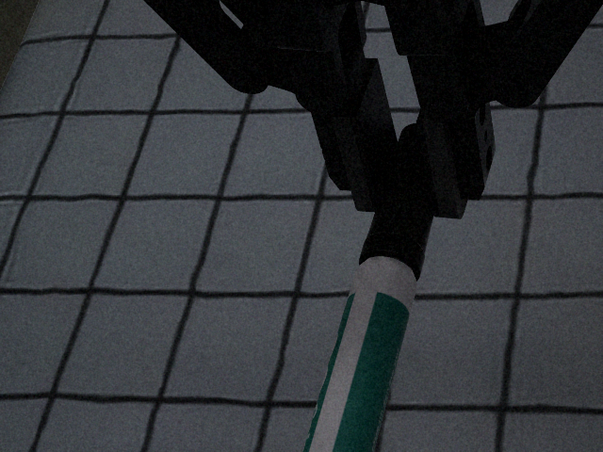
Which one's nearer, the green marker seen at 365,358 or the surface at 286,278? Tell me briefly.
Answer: The green marker seen at 365,358.
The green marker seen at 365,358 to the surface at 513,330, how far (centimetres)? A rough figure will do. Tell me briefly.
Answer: That's roughly 16 cm.
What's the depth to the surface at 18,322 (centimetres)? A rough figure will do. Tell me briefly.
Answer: Around 62 cm.
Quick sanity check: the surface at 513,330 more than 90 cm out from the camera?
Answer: No.
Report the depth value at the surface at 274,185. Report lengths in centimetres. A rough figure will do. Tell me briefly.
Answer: It's 64 cm away.
